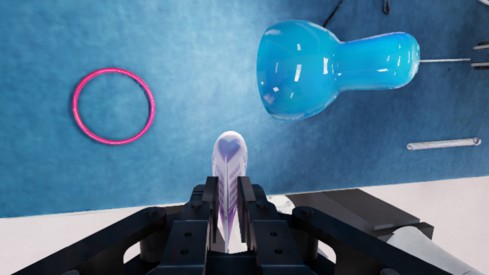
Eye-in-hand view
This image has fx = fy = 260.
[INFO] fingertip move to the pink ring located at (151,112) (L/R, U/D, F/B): Left: 11.9 cm / up: 1.8 cm / forward: 28.4 cm
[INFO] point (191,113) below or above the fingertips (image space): Above
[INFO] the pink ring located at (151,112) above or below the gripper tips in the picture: Above
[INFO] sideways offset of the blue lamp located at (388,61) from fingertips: Right: 13.3 cm
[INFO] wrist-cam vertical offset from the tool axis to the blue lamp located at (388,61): Up: 8.1 cm
